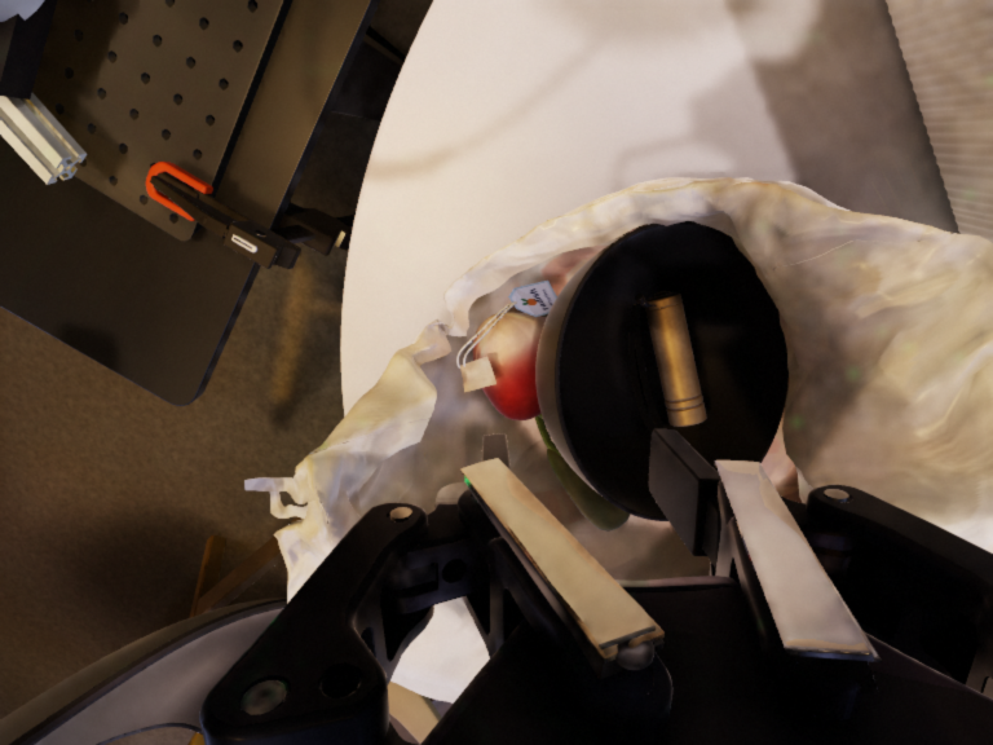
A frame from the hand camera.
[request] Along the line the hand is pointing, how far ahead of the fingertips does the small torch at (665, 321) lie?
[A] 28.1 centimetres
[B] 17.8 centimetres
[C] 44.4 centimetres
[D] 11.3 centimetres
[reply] B
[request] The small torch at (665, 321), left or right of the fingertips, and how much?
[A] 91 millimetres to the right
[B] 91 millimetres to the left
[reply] A
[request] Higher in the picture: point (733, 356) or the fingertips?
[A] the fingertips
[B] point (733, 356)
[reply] B
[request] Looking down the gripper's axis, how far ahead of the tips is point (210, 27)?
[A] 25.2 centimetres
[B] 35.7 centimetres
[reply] A
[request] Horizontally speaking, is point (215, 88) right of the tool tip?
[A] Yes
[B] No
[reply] B
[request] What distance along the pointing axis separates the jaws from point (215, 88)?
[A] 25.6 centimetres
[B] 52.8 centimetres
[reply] A
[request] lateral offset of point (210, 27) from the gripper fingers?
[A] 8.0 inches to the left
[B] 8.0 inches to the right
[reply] A
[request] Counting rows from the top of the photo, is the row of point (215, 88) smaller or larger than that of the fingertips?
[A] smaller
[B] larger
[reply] A
